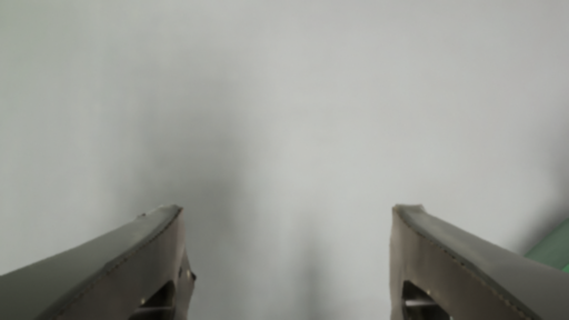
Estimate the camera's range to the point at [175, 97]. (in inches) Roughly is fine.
7 inches

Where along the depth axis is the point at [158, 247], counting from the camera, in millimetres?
72 millimetres

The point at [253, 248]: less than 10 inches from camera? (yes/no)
yes

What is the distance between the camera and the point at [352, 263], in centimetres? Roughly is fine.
17 centimetres

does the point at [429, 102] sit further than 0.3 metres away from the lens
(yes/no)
no

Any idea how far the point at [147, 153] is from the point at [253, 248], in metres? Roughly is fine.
0.05 metres

